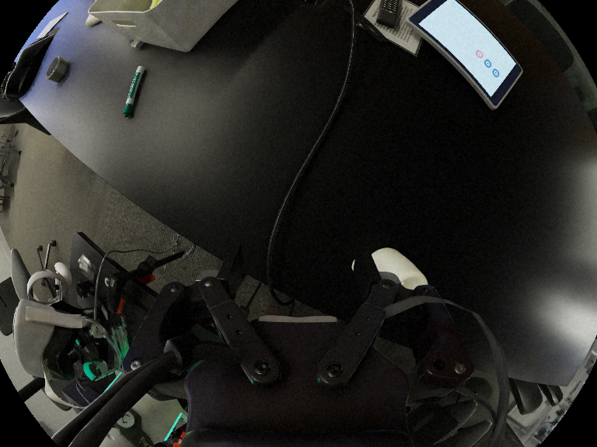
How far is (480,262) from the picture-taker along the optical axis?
369 mm

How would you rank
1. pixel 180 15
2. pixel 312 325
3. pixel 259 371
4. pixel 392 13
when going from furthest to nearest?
pixel 392 13 → pixel 180 15 → pixel 312 325 → pixel 259 371

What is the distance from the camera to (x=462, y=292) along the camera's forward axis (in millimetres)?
376

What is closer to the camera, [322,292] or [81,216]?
[322,292]

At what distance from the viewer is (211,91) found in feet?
1.143

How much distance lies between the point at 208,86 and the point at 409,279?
46.5 cm

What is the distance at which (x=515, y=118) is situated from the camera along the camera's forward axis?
33.4 cm

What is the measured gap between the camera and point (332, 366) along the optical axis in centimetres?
6.4

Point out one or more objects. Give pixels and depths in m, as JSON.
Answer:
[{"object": "white tablet", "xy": [483, 57], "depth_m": 0.274}, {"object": "vr controller", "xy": [61, 285], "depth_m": 0.254}, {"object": "black remote control", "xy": [391, 11], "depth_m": 0.302}, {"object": "vr headset", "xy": [64, 327], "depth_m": 0.193}, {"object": "black cable", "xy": [277, 299], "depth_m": 0.383}]

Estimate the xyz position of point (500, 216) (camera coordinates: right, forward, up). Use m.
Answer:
(0.446, 0.359, 0.015)

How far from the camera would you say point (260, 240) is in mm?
372

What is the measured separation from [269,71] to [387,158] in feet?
0.867

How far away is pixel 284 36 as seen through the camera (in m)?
0.335

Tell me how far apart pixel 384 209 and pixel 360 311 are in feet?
1.008

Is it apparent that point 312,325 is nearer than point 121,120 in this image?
Yes

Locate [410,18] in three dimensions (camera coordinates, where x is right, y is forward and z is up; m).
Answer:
(0.232, 0.286, 0.425)

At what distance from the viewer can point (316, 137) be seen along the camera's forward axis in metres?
0.354

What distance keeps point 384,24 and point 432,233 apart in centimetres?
44.2
